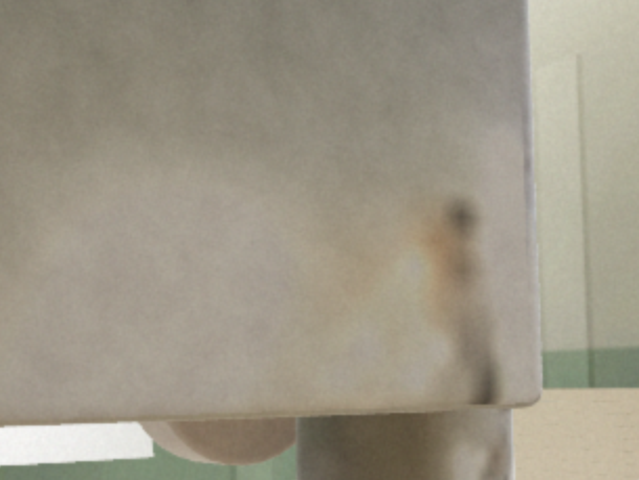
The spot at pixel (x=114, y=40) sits 23.3 cm from the camera.
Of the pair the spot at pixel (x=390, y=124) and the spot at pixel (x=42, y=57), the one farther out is the spot at pixel (x=390, y=124).
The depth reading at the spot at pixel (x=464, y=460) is 27.4 cm.
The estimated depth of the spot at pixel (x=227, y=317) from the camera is 23.9 cm.
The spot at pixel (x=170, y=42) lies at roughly 24.0 cm from the camera.
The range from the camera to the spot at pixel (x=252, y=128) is 24.9 cm.
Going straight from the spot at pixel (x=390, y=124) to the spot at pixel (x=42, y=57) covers 8.9 cm.
